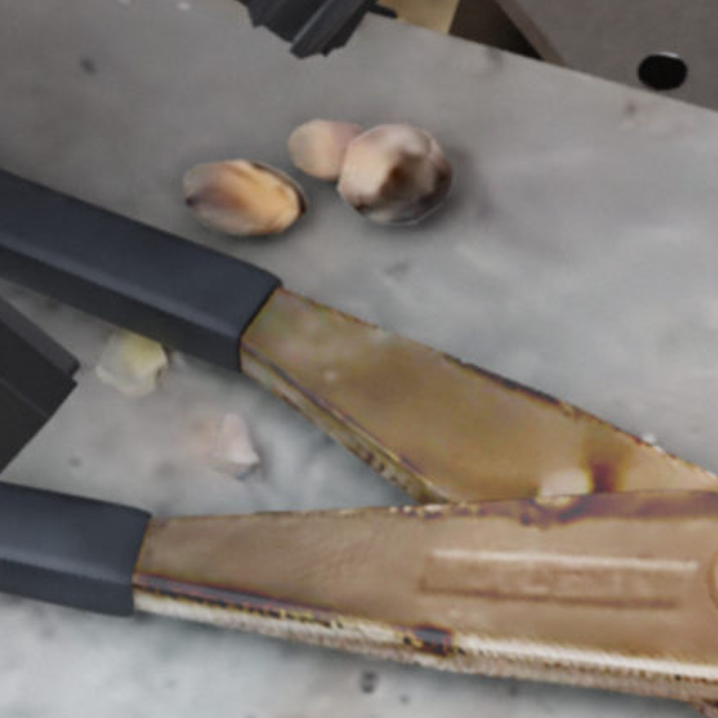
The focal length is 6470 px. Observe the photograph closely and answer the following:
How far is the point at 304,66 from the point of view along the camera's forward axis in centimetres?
89.2

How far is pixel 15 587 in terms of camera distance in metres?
0.833

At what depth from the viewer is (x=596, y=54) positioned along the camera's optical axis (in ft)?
5.330

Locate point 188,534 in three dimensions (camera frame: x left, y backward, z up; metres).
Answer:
(0.022, -0.830, -0.022)

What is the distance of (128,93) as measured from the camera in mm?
890

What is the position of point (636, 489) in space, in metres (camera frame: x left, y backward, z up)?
(-0.036, -0.836, -0.017)

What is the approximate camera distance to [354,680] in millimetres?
829

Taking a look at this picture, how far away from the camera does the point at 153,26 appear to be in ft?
2.945

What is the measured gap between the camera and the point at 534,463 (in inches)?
33.01

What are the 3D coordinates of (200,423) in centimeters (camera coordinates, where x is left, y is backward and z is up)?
(2.1, -85.5, -0.9)

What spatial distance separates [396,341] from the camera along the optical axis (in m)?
0.850

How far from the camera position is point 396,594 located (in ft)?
2.695
